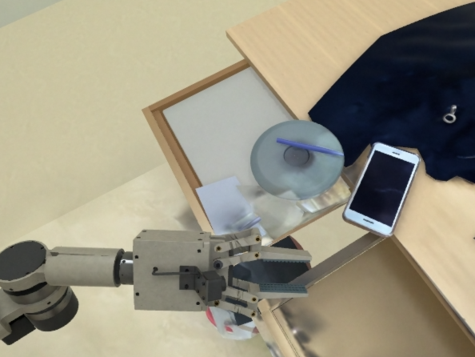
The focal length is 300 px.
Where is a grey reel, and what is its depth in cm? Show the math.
Location: (319, 172)
Edges: (250, 160), (344, 160)
Size in the image = 344 − 250 = 94 px
Actual size ≈ 16.9 cm
Depth = focal length × actual size ÷ size in the image = 300 × 16.9 ÷ 94 = 53.9 cm
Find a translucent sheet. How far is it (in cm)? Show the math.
Location: (266, 204)
Edges: (242, 185), (291, 228)
Size in the image = √((291 − 242)² + (228 − 185)²) = 65 px
Actual size ≈ 12.4 cm
Depth = focal length × actual size ÷ size in the image = 300 × 12.4 ÷ 65 = 57.2 cm
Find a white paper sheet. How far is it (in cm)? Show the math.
Location: (217, 205)
Edges: (206, 214), (244, 198)
Size in the image = √((244 − 206)² + (214 − 198)²) = 41 px
Actual size ≈ 7.8 cm
Depth = focal length × actual size ÷ size in the image = 300 × 7.8 ÷ 41 = 57.1 cm
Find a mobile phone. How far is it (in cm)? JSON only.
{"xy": [381, 211], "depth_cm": 49.1}
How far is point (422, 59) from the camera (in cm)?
57.9
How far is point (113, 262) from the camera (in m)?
0.326
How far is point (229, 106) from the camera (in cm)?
68.0
